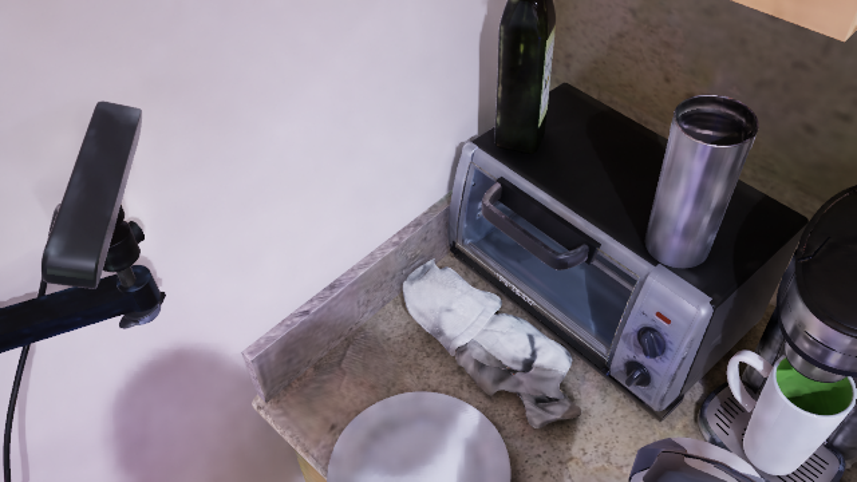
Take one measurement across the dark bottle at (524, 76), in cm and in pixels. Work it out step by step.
Real span ≈ 6.5 cm
Opposite edges: (496, 75), (550, 77)
Span in pixels = √((550 - 496)² + (77 - 75)²) = 54 px
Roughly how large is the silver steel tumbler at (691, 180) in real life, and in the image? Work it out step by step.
Real span ≈ 19.5 cm
Opposite edges: (659, 262), (726, 96)
Span in pixels = √((726 - 659)² + (262 - 96)²) = 179 px
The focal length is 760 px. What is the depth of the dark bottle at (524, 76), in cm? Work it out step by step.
Depth = focal length · real span / span in pixels = 760 · 6.5 / 54 = 91.5 cm
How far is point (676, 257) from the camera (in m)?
0.845
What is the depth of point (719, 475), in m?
0.396
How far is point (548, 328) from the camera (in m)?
1.039
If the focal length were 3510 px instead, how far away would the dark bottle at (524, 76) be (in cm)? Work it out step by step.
Depth = focal length · real span / span in pixels = 3510 · 6.5 / 54 = 422.5 cm
